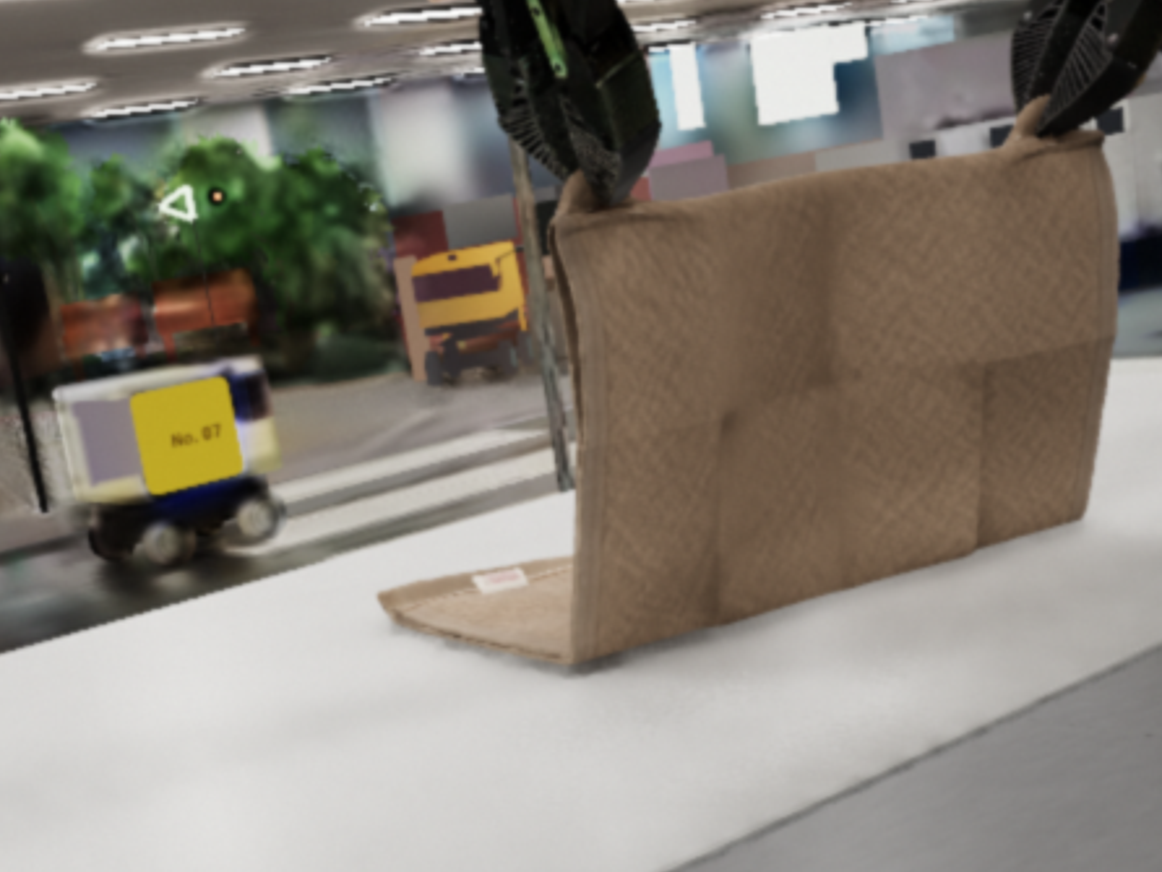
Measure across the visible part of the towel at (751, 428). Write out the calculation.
Physical size ≈ 20.6 cm
Edge pixels: (714, 193), (780, 609)
Size in the image = √((780 - 714)² + (609 - 193)²) = 421 px
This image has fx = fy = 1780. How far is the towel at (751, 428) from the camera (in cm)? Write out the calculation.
Distance = focal length · physical size / size in the image = 1780 · 20.6 / 421 = 87.1 cm
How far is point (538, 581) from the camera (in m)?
1.00
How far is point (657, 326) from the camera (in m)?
0.79
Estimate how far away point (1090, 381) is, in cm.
92.8
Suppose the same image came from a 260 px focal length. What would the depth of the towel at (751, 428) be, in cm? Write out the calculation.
Distance = focal length · physical size / size in the image = 260 · 20.6 / 421 = 12.7 cm
